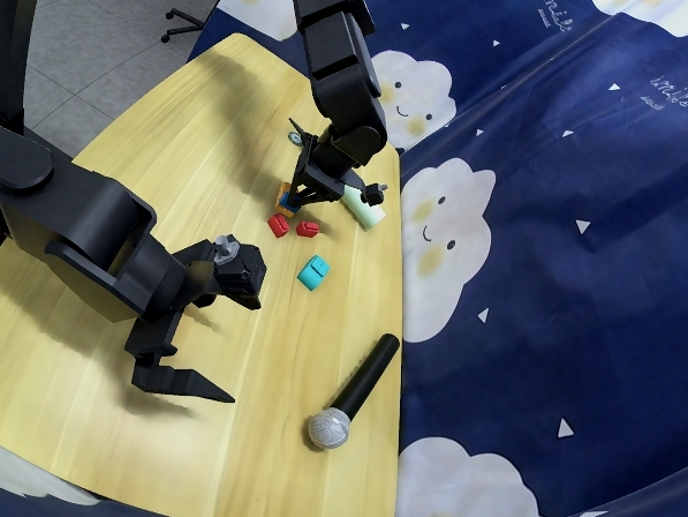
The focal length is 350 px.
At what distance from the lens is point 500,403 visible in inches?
15.78

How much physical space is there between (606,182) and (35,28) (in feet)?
7.867

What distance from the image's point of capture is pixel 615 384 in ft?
0.938

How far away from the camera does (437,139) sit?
0.914 m

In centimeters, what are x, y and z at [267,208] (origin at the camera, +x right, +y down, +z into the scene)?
(-12.3, -8.1, 54.3)

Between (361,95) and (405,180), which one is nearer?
(361,95)

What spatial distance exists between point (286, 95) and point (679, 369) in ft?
2.903

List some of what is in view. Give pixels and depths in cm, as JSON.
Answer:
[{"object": "teal curved brick", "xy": [305, 277], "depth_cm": 51.2}, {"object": "black microphone", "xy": [347, 405], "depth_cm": 41.1}]

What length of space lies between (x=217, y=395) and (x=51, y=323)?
0.199 meters

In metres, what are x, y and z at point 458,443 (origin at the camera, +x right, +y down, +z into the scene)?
(0.161, 0.261, 0.421)

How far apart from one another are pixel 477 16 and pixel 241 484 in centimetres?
106.5

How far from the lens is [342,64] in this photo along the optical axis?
1.258 ft

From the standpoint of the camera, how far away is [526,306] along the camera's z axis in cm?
43.8

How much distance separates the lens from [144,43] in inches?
60.11

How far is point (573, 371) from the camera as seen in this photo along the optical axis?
337 mm

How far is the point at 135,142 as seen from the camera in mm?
421

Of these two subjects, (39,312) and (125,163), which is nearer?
(39,312)

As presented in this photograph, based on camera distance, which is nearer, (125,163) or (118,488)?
(118,488)
